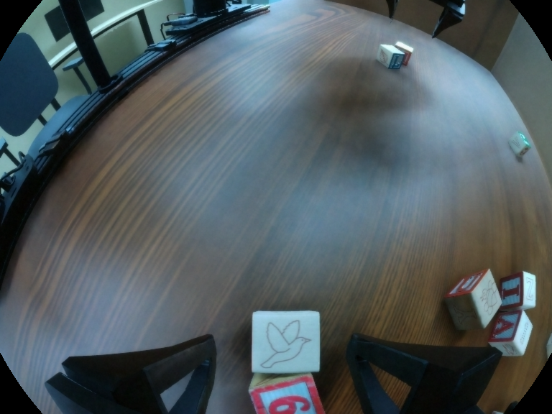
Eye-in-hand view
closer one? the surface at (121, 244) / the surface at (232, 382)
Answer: The surface at (232, 382) sits closer.
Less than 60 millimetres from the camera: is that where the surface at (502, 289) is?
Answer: no
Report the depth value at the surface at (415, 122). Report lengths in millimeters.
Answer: About 190 millimetres.
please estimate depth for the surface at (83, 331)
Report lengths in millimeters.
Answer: I'd estimate 98 millimetres.
